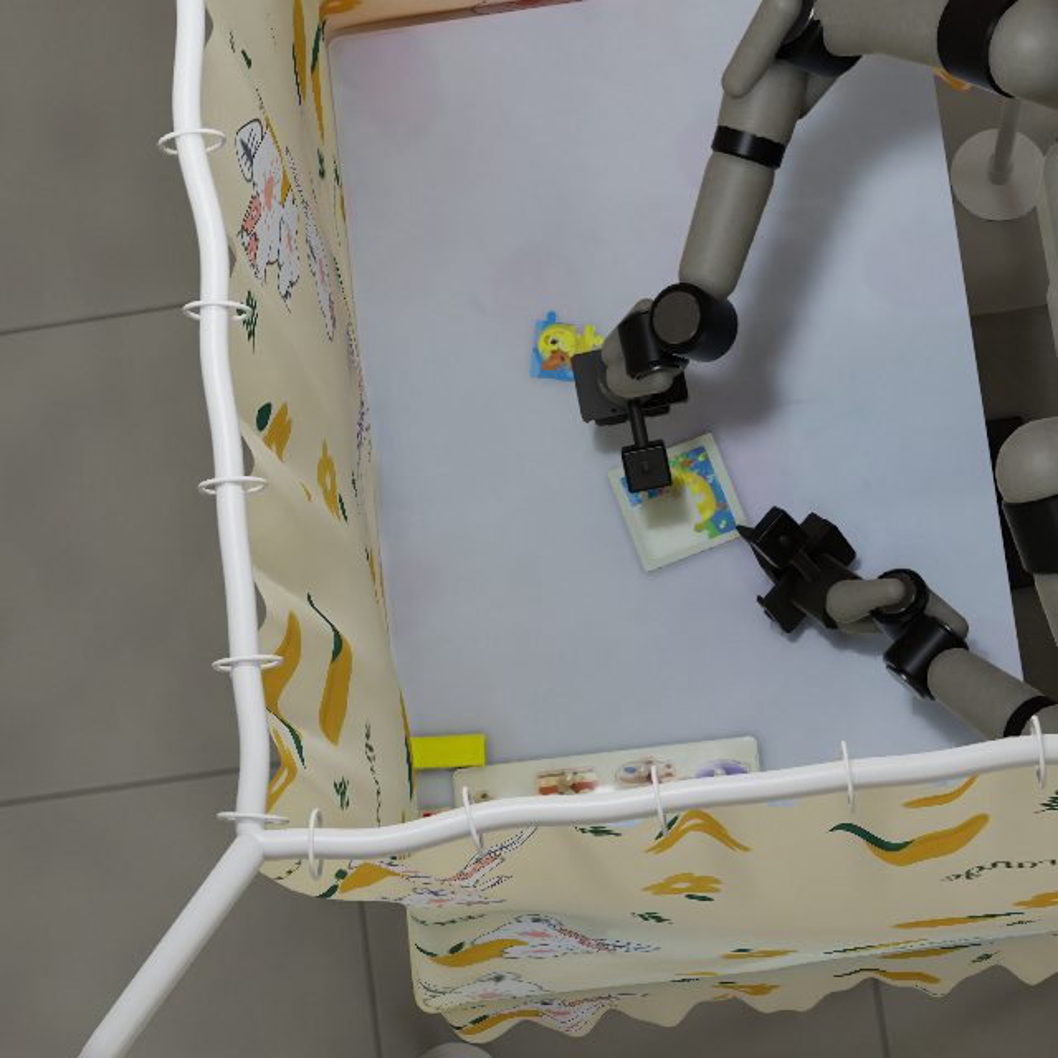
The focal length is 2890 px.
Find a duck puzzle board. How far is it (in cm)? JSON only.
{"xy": [658, 526], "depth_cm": 280.5}
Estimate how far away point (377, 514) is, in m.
2.84
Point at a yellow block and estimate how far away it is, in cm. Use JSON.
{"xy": [443, 748], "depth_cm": 277.2}
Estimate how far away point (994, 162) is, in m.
3.54
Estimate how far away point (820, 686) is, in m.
2.76
